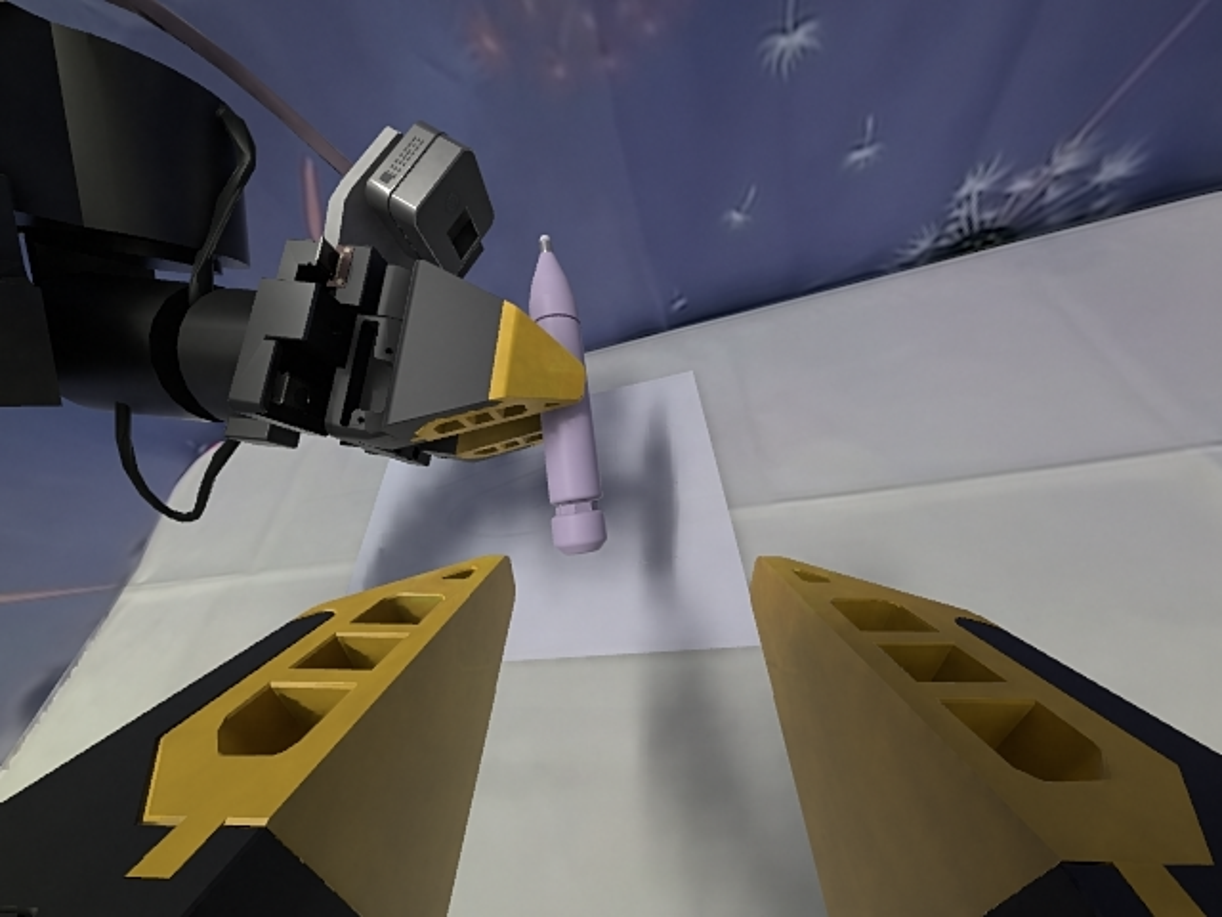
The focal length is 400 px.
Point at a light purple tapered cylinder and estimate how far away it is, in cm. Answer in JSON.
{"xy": [569, 488], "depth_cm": 15.2}
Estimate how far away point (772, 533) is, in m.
0.238
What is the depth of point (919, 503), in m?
0.223
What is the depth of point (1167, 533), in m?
0.185
